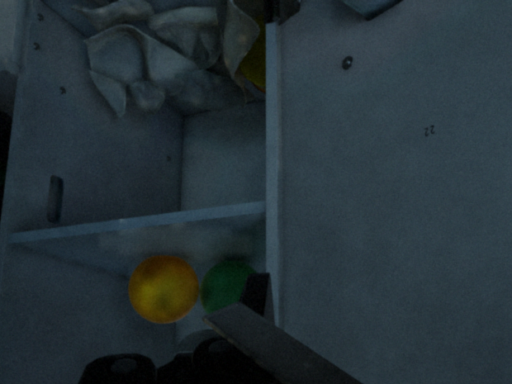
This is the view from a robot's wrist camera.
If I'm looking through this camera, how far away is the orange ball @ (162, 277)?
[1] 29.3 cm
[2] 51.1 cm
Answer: [2] 51.1 cm
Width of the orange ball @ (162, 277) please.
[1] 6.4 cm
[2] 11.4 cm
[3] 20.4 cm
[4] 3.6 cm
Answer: [1] 6.4 cm
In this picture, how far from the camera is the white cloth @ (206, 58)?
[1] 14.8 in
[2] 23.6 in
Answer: [2] 23.6 in
